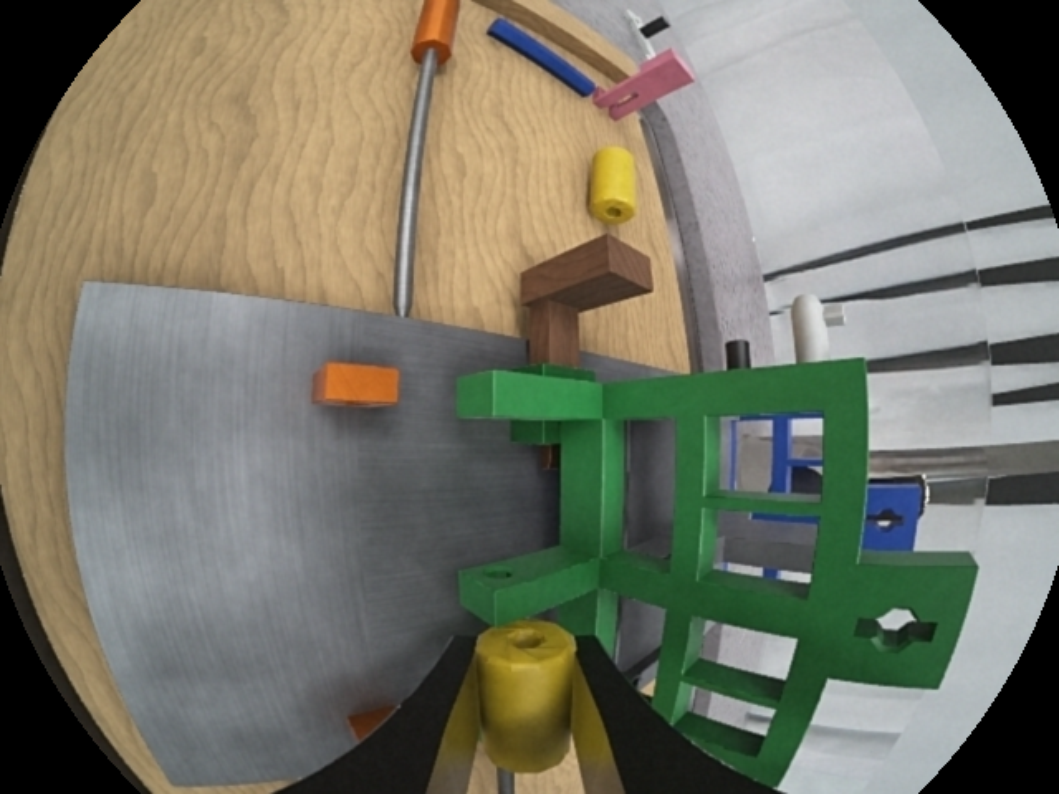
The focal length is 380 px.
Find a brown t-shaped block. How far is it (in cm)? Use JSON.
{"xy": [560, 295], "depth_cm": 11.5}
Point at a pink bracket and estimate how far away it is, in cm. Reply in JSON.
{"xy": [652, 80], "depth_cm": 16.0}
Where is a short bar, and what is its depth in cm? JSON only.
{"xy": [533, 52], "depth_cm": 14.5}
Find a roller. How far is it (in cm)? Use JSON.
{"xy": [533, 698], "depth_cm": 6.2}
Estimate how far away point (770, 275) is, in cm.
36.3
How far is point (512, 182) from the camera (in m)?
0.140
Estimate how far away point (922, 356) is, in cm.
23.8
